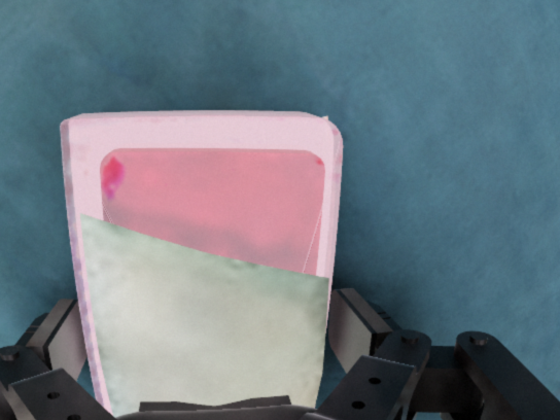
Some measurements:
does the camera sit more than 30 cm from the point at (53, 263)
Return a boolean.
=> False
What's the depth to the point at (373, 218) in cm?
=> 15.6 cm
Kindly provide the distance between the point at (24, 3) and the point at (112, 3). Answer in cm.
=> 3.0 cm
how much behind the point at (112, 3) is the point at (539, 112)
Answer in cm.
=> 4.0 cm
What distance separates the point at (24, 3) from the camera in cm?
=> 11.1 cm
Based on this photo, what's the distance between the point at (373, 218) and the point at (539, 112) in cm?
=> 8.7 cm
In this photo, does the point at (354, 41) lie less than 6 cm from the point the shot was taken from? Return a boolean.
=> False
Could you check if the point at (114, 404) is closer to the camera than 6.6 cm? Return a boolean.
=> False
